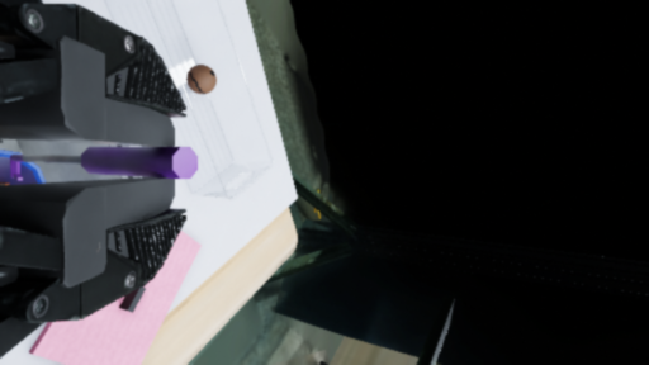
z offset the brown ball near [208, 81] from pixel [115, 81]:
38.4 cm
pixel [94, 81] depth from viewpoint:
12.2 cm
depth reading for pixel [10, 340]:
10.3 cm
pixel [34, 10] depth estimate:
10.2 cm
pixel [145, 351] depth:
48.9 cm
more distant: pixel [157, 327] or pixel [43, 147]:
pixel [157, 327]
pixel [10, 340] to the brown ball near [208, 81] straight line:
45.1 cm
